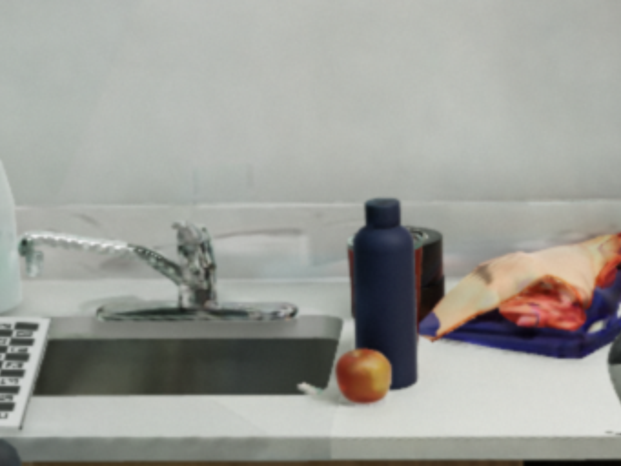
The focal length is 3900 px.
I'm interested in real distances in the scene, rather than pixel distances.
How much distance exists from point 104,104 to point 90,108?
0.019m

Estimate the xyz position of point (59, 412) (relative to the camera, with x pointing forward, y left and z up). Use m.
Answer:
(4.488, 0.290, -0.207)

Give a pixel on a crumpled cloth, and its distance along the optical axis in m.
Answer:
[476,297], 4.719 m

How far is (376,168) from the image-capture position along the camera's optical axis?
4.956m

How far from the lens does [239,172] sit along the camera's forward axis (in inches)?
195.72

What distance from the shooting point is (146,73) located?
494.7 centimetres

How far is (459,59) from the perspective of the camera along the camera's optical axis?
4910 millimetres

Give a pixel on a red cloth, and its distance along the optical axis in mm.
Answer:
[527,306], 4675 mm

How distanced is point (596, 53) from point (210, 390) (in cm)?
64.2

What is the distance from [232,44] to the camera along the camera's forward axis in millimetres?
4928

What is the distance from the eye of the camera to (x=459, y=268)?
4.970 meters

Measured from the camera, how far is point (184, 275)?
481.9cm

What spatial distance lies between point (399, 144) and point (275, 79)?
0.178m

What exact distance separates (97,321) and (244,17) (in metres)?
0.427

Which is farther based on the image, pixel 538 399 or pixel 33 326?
pixel 33 326

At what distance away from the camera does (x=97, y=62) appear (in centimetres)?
494.8

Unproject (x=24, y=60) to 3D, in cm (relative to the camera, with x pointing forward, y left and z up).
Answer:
(495.5, 36.4, 21.9)
